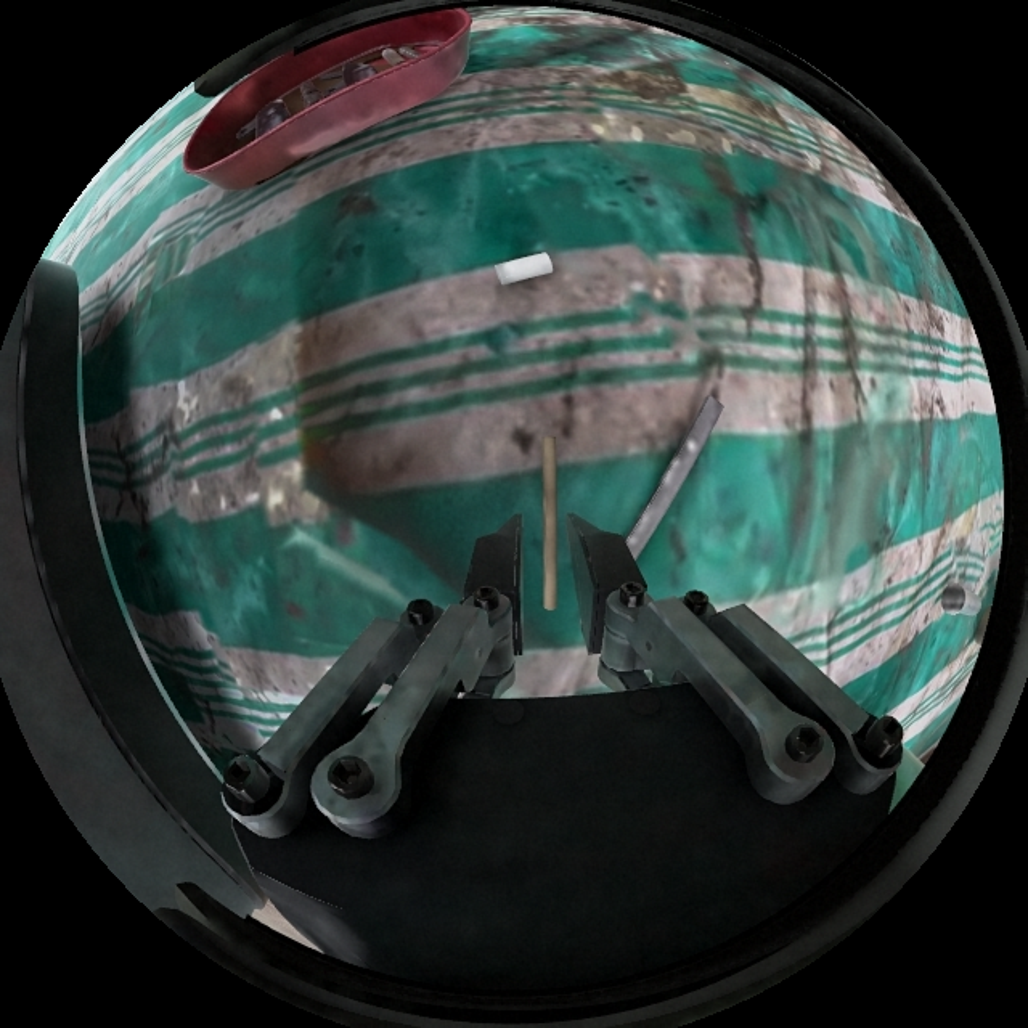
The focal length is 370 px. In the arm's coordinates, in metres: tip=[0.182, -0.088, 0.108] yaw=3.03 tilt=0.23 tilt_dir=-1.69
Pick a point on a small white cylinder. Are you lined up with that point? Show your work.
Small white cylinder: at (503, 272)
Going straight down, the gripper lands at: (542, 512)
Gap right in the image ~ -0.012 m
Gap up in the image ~ 0.100 m
Image right, in the arm's axes = (cos(yaw), sin(yaw)) = (cos(3.03), sin(3.03)) = (-0.994, 0.111)
Image up, in the arm's axes = (-sin(yaw), cos(yaw)) = (-0.111, -0.994)
Move = gap right * image right + gap up * image up = -0.012 * (-0.994, 0.111) + 0.100 * (-0.111, -0.994) = (0.001, -0.101) m
Goal = tip + move = (0.182, -0.088) + (0.001, -0.101) = (0.183, -0.189) m
Length of the move = sqrt(0.001**2 + (-0.101)**2) = 0.101 m
Lined up (within 0.02 m)? 0.101 >= 0.02, so no
